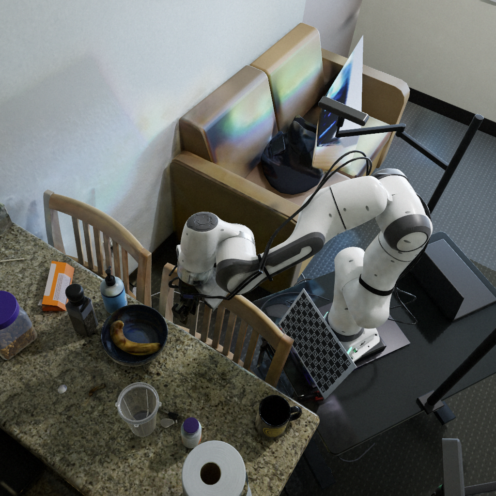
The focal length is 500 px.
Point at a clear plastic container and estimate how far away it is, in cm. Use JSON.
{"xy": [144, 407], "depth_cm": 132.4}
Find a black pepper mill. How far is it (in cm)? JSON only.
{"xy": [83, 315], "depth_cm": 138.7}
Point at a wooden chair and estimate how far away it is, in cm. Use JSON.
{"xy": [55, 239], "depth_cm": 186.1}
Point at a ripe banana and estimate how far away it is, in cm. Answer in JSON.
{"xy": [141, 348], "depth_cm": 141.7}
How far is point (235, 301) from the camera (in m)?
1.521
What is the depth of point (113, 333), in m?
1.435
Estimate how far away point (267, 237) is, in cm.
237.3
